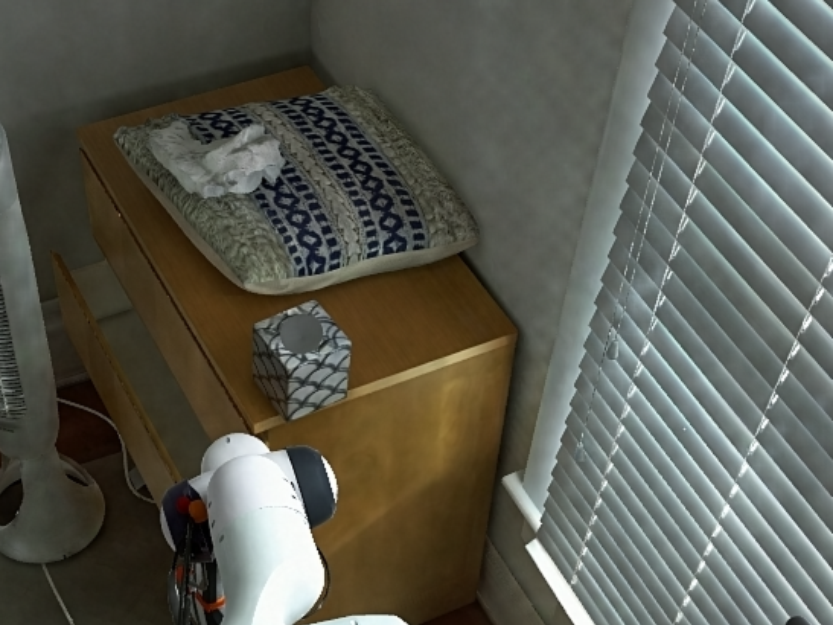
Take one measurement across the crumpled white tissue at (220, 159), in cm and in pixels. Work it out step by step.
Actual span: about 21.7 cm
Edges: (155, 157), (286, 162)
Span in the image = sqrt((286 - 155)^2 + (162 - 157)^2) = 131 px
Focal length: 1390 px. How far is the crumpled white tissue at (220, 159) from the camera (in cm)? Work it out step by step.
Depth = focal length * actual span / span in the image = 1390 * 21.7 / 131 = 230.3 cm
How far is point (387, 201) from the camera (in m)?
2.320
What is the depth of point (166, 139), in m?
2.319
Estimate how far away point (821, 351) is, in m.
1.498
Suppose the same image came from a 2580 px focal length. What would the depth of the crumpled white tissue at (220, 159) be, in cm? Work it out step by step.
Depth = focal length * actual span / span in the image = 2580 * 21.7 / 131 = 427.4 cm
